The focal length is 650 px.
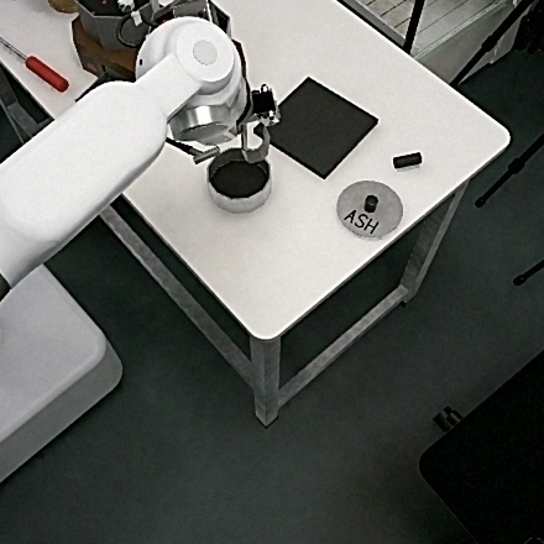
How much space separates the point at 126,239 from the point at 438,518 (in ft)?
3.287

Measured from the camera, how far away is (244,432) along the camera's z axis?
1.632 m

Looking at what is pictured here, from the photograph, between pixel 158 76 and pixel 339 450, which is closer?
pixel 158 76

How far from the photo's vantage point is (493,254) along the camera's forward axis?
6.105 feet

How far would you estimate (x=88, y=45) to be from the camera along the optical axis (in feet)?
3.771

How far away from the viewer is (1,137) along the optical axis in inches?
80.54

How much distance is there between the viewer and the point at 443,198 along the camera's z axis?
109.4 centimetres

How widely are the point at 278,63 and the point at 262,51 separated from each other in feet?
0.146

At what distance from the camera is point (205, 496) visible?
156.4 centimetres

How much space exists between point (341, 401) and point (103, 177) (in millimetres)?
1275

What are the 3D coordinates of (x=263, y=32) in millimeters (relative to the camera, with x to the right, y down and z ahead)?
(-16, -472, 1265)

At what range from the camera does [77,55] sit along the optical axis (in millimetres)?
1237

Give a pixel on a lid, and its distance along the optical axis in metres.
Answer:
(385, 215), 1.066 metres

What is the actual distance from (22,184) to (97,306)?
4.451 feet

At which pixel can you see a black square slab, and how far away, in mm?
(327, 130), 1137 mm

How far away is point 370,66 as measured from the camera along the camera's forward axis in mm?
1226

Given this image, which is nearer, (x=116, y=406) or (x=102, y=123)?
(x=102, y=123)

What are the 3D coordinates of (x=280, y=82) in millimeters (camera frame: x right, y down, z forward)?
(15, -357, 1207)
